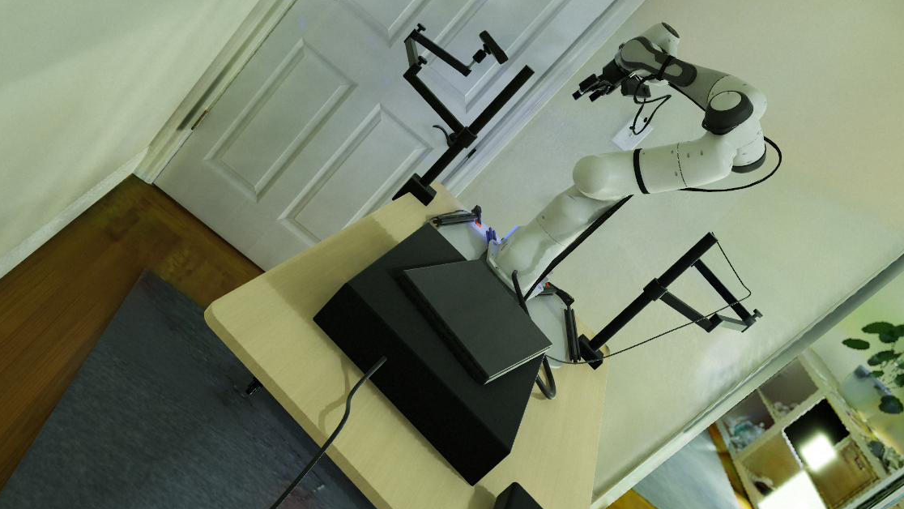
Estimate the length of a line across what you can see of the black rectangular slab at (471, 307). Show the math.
True size ≈ 23.2 cm
Opposite edges: (437, 265), (518, 366)
Size in pixels = √((518 − 437)² + (366 − 265)²) = 129 px
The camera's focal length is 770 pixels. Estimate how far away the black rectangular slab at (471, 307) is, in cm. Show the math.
Distance = focal length × true size / size in pixels = 770 × 23.2 / 129 = 138.5 cm
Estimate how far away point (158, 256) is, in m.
2.58
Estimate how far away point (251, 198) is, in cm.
285.2
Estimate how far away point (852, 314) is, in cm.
281.4
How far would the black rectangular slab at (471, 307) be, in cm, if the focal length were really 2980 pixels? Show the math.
Distance = focal length × true size / size in pixels = 2980 × 23.2 / 129 = 535.9 cm
